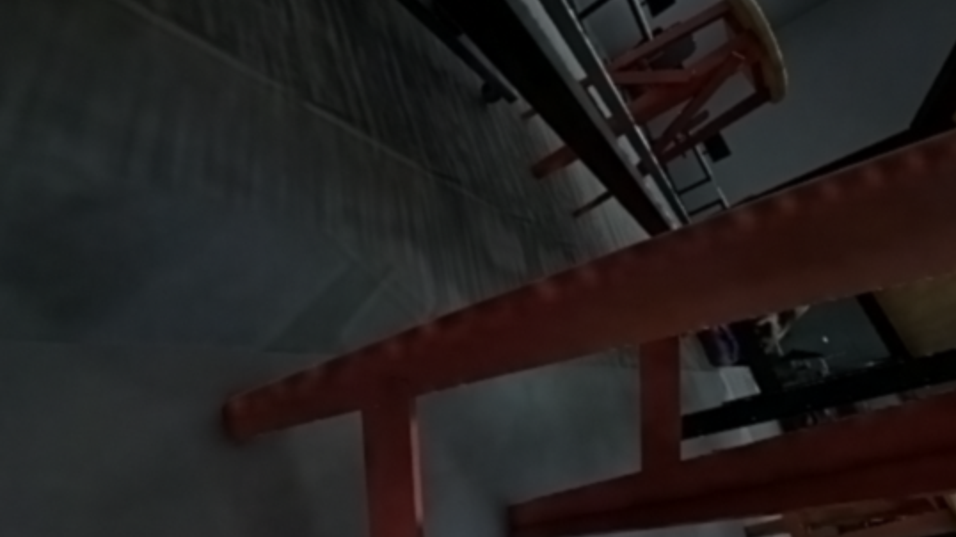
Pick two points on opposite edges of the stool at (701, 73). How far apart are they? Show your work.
Actual size ≈ 32.3 cm
Endpoints: (675, 26), (730, 124)
Size in pixels = sqrt((730 - 675)^2 + (124 - 26)^2) = 112 px
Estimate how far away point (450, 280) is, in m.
0.69
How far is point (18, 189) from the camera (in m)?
0.29
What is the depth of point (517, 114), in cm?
140.5
